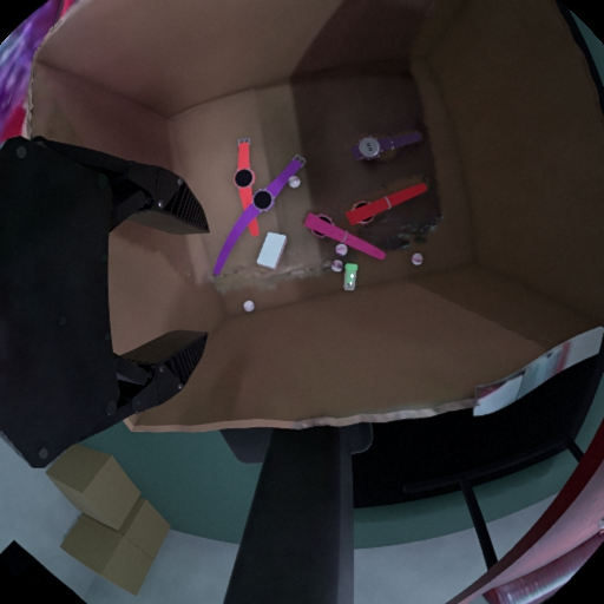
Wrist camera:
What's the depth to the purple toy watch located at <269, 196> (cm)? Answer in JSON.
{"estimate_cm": 41.5}
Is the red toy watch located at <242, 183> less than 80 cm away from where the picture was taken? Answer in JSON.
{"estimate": true}
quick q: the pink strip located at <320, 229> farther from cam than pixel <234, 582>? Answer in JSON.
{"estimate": true}
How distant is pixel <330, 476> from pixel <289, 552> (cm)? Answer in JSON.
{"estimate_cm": 13.8}
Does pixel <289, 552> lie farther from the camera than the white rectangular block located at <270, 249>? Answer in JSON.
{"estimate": false}
